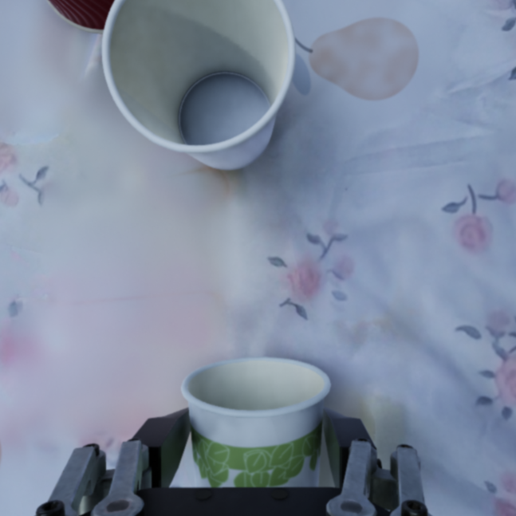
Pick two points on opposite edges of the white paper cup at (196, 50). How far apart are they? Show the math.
Physical size ≈ 6.8 cm
Endpoints: (106, 17), (289, 86)
Size in pixels = √((289 − 106)² + (86 − 17)²) = 196 px
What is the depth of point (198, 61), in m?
0.200
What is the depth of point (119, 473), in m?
0.104
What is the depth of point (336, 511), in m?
0.088
